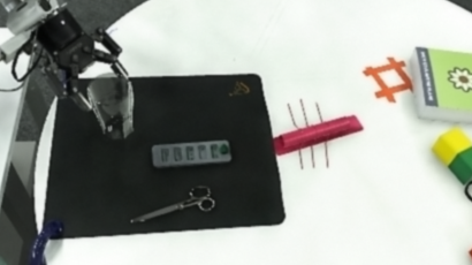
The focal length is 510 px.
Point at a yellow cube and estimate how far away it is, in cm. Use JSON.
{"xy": [443, 150], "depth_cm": 103.9}
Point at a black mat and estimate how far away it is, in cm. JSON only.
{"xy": [106, 167], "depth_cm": 97.4}
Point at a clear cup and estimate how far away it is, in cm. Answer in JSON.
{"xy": [113, 120], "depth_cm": 94.7}
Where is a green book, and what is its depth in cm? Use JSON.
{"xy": [439, 85], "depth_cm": 111.5}
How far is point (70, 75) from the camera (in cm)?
91.3
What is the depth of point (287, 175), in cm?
100.4
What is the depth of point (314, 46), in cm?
121.3
